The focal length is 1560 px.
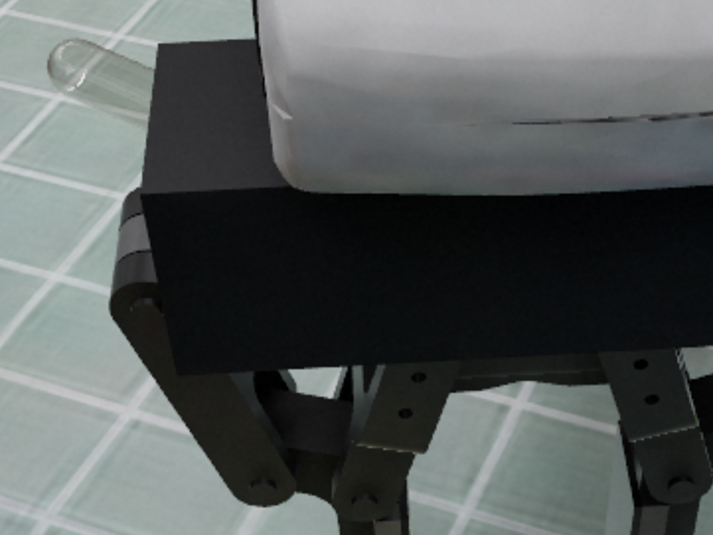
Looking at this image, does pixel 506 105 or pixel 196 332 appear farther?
pixel 196 332

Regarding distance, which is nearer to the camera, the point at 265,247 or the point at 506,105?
the point at 506,105

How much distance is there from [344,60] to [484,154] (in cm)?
1.5

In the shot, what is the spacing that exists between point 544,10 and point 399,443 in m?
0.146

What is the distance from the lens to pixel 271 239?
15.3 cm

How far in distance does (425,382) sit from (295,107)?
128 millimetres

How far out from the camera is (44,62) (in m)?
0.530

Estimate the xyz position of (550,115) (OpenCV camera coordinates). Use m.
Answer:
(0.016, -0.013, 0.131)

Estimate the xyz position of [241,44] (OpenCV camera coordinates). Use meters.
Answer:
(-0.012, -0.024, 0.167)

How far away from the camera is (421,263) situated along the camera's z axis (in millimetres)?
156

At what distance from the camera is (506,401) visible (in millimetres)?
398

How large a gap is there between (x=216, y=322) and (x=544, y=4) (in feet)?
0.169

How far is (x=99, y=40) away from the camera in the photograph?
1.765 ft

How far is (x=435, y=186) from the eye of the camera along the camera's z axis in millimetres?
138

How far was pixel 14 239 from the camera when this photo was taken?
0.460 meters

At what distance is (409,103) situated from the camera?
131 mm
